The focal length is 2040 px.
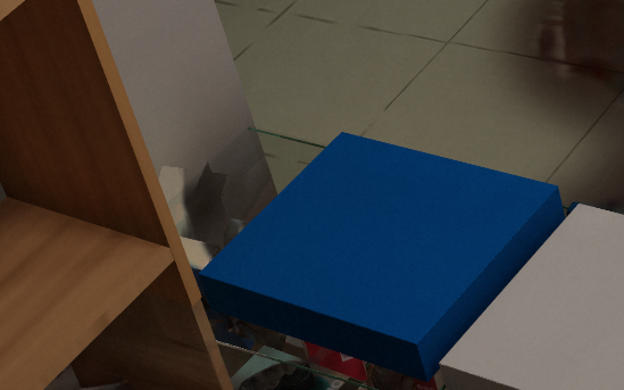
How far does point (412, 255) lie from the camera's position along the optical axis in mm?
2168

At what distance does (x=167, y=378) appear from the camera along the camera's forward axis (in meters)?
2.288

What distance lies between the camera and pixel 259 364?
2408 mm

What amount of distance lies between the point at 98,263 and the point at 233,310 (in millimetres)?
192

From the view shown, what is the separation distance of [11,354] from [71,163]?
0.218m

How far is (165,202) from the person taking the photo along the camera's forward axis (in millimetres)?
2083

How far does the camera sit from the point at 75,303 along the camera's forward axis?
2.070 metres

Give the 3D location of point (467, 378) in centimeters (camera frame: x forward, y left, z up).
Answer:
(203.4, -15.5, -18.3)

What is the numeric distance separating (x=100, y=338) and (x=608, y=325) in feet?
1.992

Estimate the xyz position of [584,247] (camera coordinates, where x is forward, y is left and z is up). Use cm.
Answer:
(213.5, -28.6, -5.5)

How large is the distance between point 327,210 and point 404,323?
229 millimetres

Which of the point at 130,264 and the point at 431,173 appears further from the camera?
the point at 431,173

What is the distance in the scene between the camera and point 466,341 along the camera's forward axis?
6.774 ft

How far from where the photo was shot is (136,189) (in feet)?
6.796

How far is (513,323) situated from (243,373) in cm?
44.6

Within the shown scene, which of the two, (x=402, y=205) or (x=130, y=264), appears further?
(x=402, y=205)

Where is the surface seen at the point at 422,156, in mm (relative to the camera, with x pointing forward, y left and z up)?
(2304, -125, 44)

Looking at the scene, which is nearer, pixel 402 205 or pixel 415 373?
pixel 415 373

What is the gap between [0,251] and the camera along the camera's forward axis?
2174mm

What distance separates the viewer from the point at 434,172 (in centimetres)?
227.4

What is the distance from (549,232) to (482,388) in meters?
0.249
